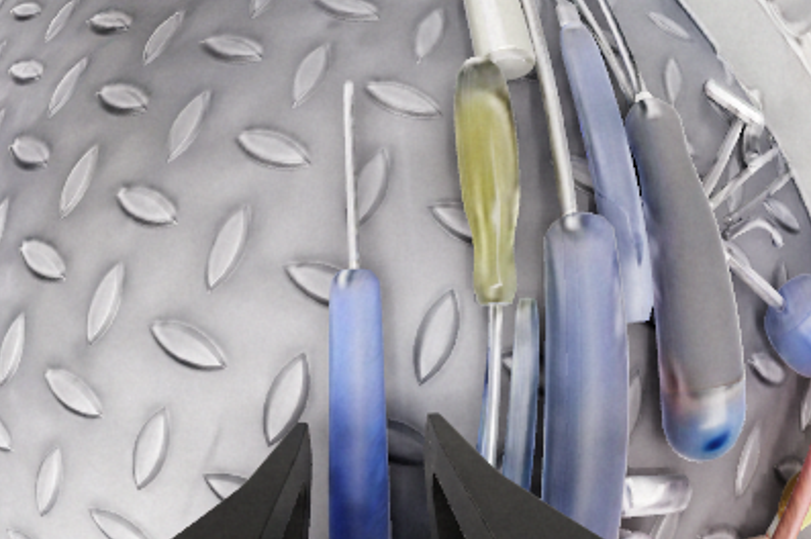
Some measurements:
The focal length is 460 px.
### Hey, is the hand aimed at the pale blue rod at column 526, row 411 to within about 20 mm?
no

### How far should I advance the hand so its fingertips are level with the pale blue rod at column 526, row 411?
roughly 6 mm

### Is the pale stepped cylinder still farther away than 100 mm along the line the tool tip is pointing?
no

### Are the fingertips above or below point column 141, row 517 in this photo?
above

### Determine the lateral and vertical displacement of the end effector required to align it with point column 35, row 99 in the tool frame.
left: 140 mm and up: 88 mm

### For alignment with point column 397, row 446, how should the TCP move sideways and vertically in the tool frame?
right: 9 mm and down: 10 mm

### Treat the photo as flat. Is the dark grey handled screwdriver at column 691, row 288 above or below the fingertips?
above

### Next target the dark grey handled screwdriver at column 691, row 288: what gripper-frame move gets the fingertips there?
right: 92 mm, up: 35 mm and forward: 11 mm

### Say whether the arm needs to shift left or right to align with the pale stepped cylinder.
right

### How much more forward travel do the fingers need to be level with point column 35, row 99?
roughly 85 mm

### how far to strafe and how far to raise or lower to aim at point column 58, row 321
left: 103 mm and up: 13 mm

